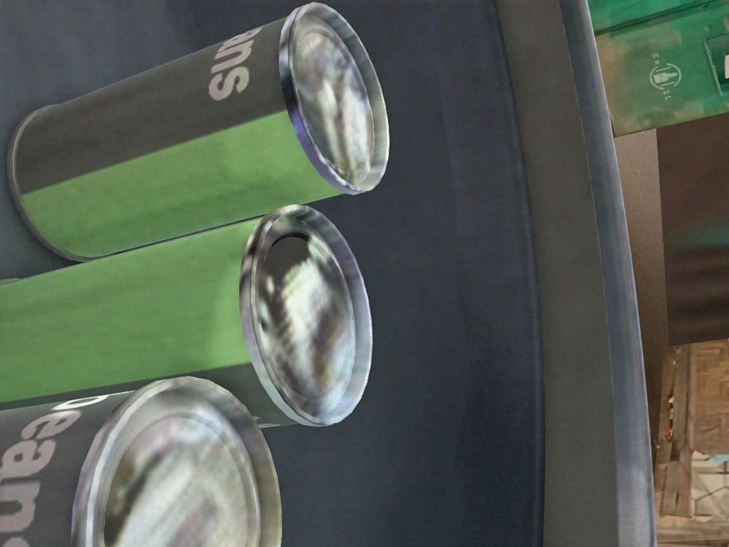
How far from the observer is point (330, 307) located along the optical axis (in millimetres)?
206

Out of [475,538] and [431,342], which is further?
[431,342]

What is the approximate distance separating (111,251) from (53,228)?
1.9 centimetres

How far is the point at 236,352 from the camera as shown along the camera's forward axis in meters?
0.176

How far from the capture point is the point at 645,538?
0.802 feet

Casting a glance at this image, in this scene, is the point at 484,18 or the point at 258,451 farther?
the point at 484,18

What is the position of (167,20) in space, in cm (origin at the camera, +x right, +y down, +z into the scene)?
(-7.7, -9.8, 32.9)

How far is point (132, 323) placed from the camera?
0.620 ft

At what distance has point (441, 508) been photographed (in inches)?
10.33

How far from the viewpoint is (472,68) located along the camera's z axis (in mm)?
309

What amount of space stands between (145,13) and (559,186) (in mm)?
166

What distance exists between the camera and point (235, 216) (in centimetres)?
23.8

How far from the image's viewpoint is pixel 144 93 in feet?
0.748

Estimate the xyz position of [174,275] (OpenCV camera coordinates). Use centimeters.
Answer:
(-4.2, 0.0, 18.7)

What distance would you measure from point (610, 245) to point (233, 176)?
138 mm

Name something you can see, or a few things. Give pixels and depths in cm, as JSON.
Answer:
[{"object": "small can", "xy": [135, 136], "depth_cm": 22.6}]

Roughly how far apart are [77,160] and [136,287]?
6.4 cm

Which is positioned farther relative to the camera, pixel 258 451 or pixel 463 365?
pixel 463 365
